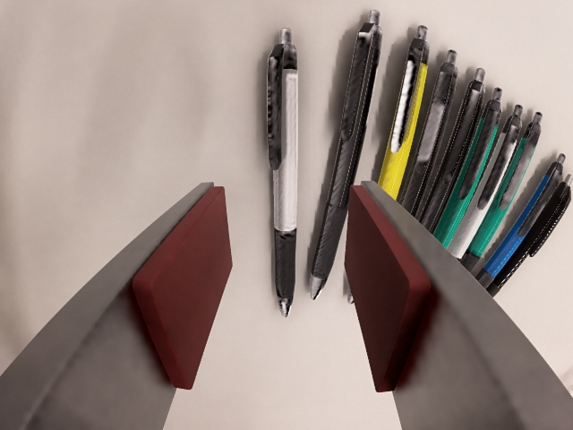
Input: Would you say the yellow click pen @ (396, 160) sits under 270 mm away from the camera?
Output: yes
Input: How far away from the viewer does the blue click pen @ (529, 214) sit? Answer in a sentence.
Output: Looking through the camera, the blue click pen @ (529, 214) is about 123 mm away.
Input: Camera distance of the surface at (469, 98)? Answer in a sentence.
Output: The surface at (469, 98) is at a depth of 103 mm.
